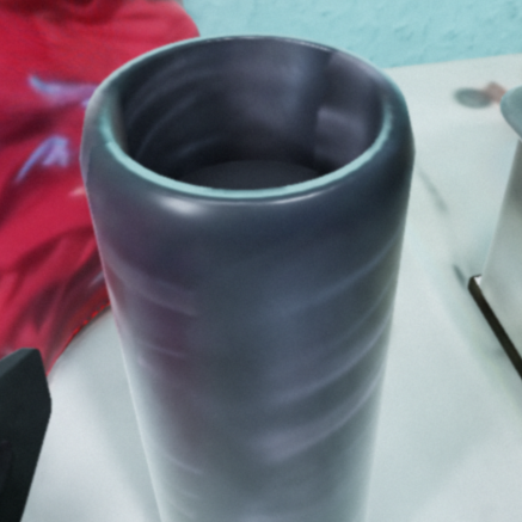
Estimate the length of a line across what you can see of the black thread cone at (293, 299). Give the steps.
Physical size: about 5.4 cm
Endpoints: (110, 299), (395, 299)
Apparent size = 395 - 110 = 285 px
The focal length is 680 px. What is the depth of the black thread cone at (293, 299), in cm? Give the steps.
Depth = focal length * physical size / apparent size = 680 * 5.4 / 285 = 12.9 cm
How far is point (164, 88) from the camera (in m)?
0.137
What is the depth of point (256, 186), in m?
0.151
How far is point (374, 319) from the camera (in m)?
0.129
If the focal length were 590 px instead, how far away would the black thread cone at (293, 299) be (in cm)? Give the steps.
Depth = focal length * physical size / apparent size = 590 * 5.4 / 285 = 11.2 cm
